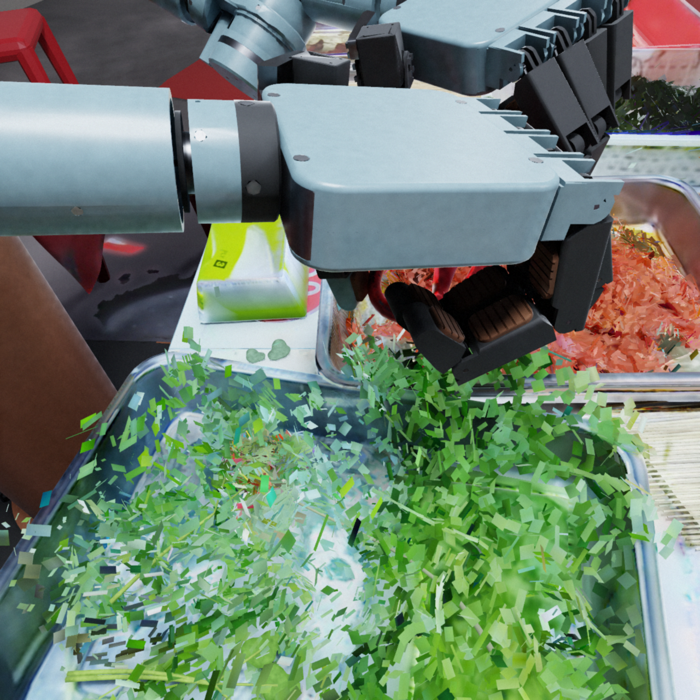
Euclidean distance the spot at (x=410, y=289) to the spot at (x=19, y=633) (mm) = 288
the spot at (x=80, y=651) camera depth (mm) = 298
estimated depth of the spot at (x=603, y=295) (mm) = 439
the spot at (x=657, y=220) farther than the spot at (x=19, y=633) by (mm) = 237
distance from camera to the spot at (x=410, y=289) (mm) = 238
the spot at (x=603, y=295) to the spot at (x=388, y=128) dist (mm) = 317
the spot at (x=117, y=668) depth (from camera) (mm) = 294
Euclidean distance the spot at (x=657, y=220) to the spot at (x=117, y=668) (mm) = 588
